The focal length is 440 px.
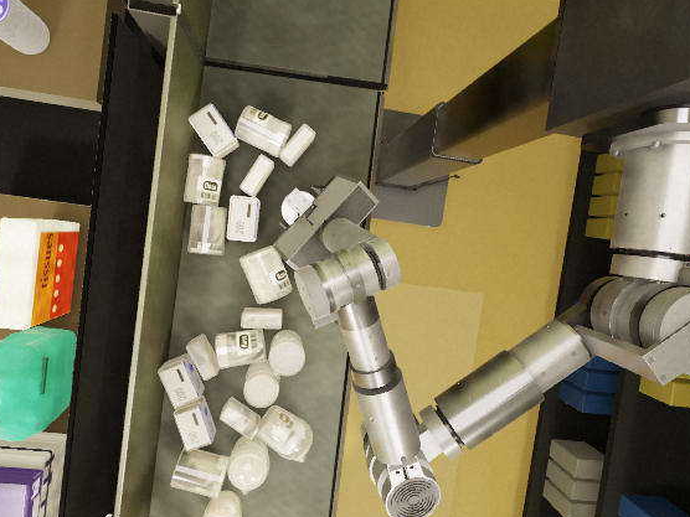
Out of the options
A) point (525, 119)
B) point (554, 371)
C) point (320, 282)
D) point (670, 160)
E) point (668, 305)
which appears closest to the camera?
point (320, 282)

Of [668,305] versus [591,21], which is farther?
[591,21]

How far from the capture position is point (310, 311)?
0.46 m

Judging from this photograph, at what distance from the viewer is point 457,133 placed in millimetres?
1105

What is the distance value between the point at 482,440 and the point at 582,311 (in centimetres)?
22.3

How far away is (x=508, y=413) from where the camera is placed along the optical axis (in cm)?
59.4

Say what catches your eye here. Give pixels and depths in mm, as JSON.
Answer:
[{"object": "water bottle", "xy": [16, 30], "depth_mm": 610}, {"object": "small rectangular box", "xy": [297, 141], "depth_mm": 774}, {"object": "round tub", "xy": [199, 468], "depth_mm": 774}, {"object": "green pack", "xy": [17, 372], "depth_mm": 558}]

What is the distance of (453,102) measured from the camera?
3.810 feet

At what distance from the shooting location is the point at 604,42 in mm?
588

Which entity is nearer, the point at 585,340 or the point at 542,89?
the point at 585,340

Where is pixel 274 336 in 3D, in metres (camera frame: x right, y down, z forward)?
(-0.133, 0.147, 0.828)

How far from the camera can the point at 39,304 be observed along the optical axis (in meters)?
0.58

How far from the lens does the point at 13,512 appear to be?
0.58 meters

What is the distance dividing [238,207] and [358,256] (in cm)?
37.8

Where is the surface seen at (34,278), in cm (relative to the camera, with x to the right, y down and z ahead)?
(-40.3, 2.6, 55.8)

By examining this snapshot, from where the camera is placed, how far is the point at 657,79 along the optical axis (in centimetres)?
49.5

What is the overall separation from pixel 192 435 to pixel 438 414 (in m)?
0.44

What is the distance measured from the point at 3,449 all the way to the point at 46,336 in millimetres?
175
